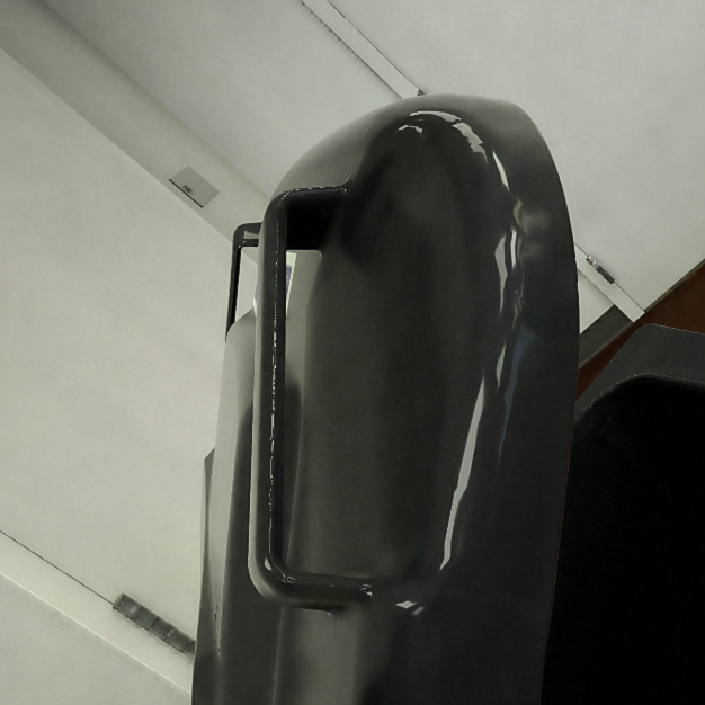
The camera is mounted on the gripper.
> What is the direct line distance between the surface at (x=515, y=688) and the surface at (x=420, y=665)?
1.7cm
> Which of the surface at (x=26, y=472) and the surface at (x=342, y=362) is at the greater distance from the camera?
The surface at (x=26, y=472)
> By how much does the camera's distance to the surface at (x=396, y=289) exceed its distance to the surface at (x=480, y=226)?
2.3cm
> Need to know the nearer one: the surface at (x=515, y=688) or the surface at (x=609, y=663).
The surface at (x=515, y=688)
> Give the 3D distance separating the surface at (x=26, y=472) and the surface at (x=609, y=663).
75.7cm
> Depth of the surface at (x=420, y=665) from the viewer?
12.5cm
> What is the true 3D distance from the surface at (x=342, y=362) to the surface at (x=396, y=289)?
2.6cm
